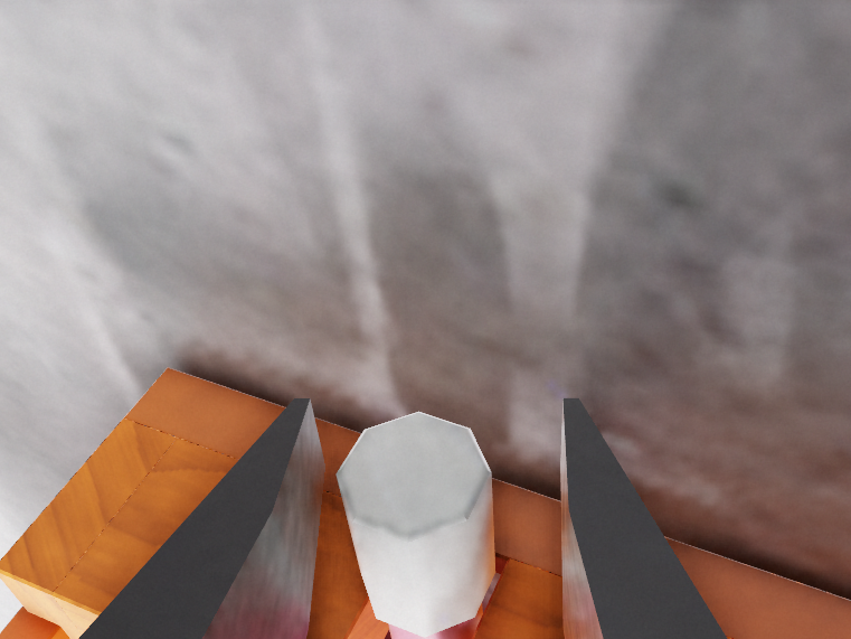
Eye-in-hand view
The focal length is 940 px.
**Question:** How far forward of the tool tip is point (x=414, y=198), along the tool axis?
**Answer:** That'd be 1 cm.

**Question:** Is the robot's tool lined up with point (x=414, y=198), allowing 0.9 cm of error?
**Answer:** no

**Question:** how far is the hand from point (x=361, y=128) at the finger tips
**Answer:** 3 cm away.

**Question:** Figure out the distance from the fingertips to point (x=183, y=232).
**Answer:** Something like 4 cm.

